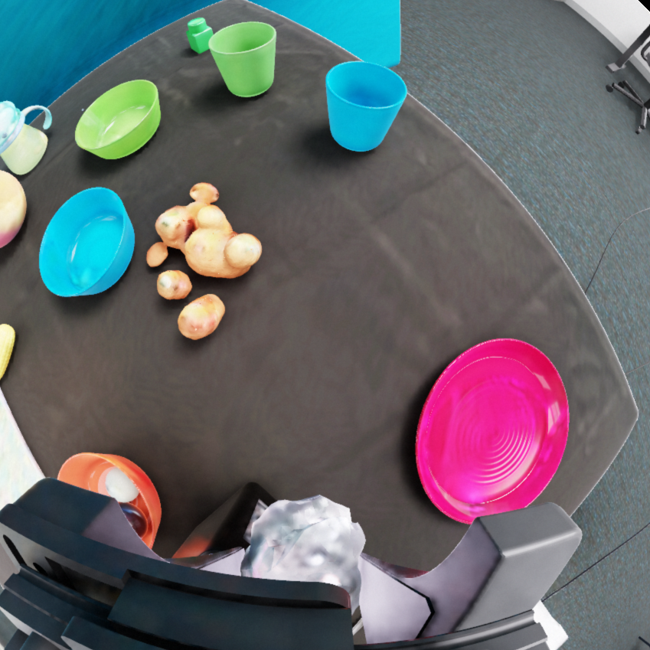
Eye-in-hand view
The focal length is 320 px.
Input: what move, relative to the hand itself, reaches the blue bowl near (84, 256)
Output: Left: 9.9 inches, up: 6.2 inches, forward: 7.7 inches
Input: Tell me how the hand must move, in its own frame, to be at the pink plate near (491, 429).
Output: Right: 7.2 inches, down: 0.7 inches, forward: 6.0 inches
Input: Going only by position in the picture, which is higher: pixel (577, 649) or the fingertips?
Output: The fingertips
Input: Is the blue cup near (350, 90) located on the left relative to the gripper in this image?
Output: No
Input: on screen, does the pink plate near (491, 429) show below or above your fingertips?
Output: Above
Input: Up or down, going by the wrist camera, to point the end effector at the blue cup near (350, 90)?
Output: Up
